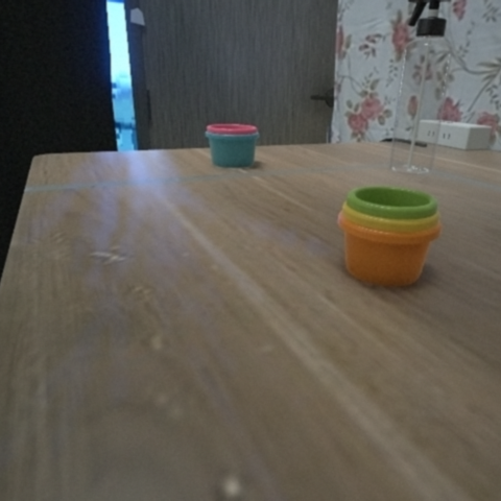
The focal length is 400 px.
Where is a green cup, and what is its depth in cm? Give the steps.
Pixel: (372, 206)
Endpoints: (346, 199), (438, 206)
Size in pixels = sqrt((438 - 346)^2 + (206 - 199)^2) = 92 px
Actual size ≈ 4.7 cm
Depth = focal length * actual size / size in pixels = 400 * 4.7 / 92 = 20.4 cm
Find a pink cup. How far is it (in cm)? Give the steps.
Pixel: (232, 130)
Endpoints: (206, 129), (256, 129)
Size in pixels = 256 - 206 = 50 px
Actual size ≈ 6.0 cm
Depth = focal length * actual size / size in pixels = 400 * 6.0 / 50 = 48.0 cm
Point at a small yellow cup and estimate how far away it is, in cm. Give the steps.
Pixel: (354, 218)
Endpoints: (342, 213), (439, 223)
Size in pixels = sqrt((439 - 342)^2 + (223 - 213)^2) = 98 px
Actual size ≈ 5.0 cm
Depth = focal length * actual size / size in pixels = 400 * 5.0 / 98 = 20.4 cm
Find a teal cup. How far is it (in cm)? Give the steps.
Pixel: (240, 156)
Endpoints: (209, 149), (254, 150)
Size in pixels = sqrt((254 - 209)^2 + (150 - 149)^2) = 45 px
Actual size ≈ 5.5 cm
Depth = focal length * actual size / size in pixels = 400 * 5.5 / 45 = 48.9 cm
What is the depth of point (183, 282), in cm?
21.2
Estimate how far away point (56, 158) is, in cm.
51.4
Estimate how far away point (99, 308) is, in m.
0.185
